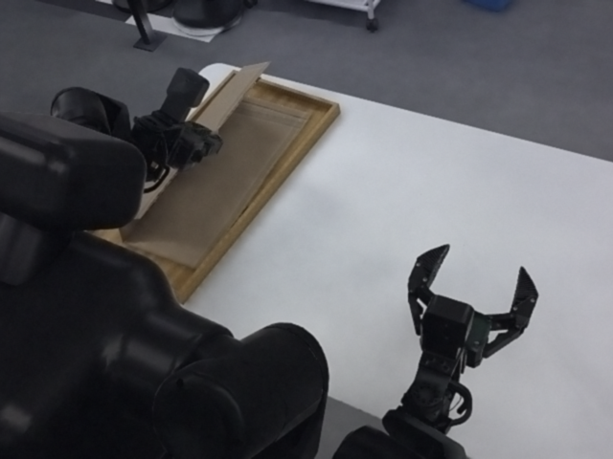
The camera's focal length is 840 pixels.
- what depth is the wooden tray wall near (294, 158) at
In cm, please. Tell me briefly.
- Looks like 155 cm.
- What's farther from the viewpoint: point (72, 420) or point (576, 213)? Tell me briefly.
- That's point (576, 213).
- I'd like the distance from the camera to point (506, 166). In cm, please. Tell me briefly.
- I'd estimate 148 cm.
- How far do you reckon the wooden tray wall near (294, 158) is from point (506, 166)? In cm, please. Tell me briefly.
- I get 38 cm.
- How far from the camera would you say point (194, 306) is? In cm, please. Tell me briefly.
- The depth is 141 cm.
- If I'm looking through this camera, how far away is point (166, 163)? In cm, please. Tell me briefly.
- Roughly 129 cm.
